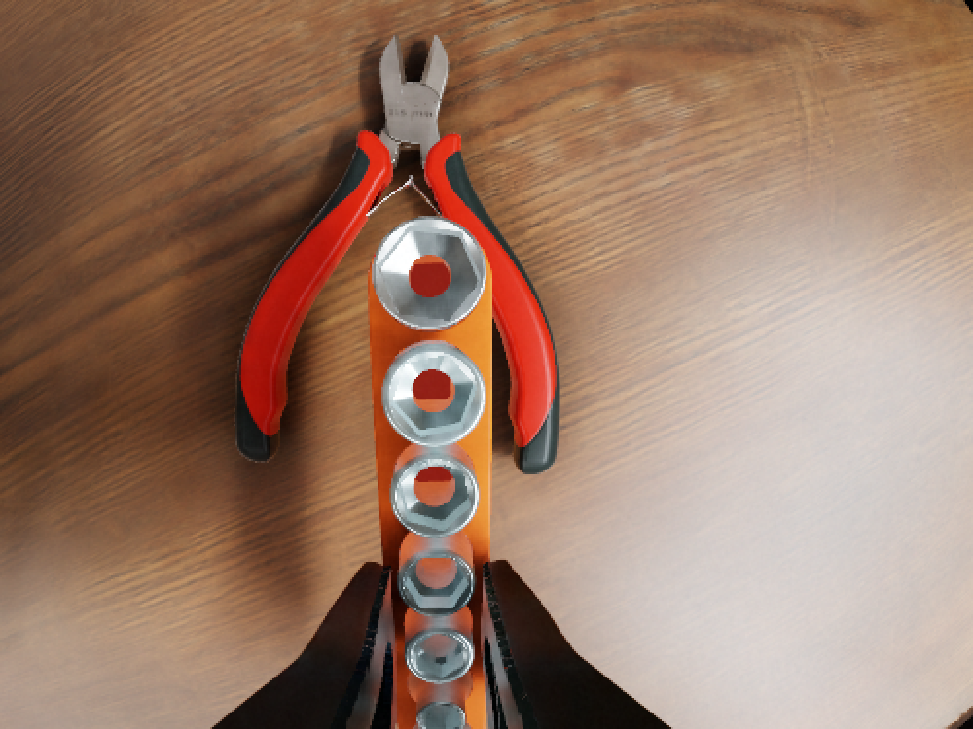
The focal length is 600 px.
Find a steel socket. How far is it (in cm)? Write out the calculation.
Location: (458, 422)
Edge pixels: (405, 438), (462, 351)
Span in pixels = sqrt((462 - 405)^2 + (438 - 351)^2) = 104 px
Actual span ≈ 1.4 cm
Depth = focal length * actual span / span in pixels = 600 * 1.4 / 104 = 8.1 cm
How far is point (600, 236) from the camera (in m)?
0.143
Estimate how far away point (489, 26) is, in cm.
13.1
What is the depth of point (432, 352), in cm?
7.8
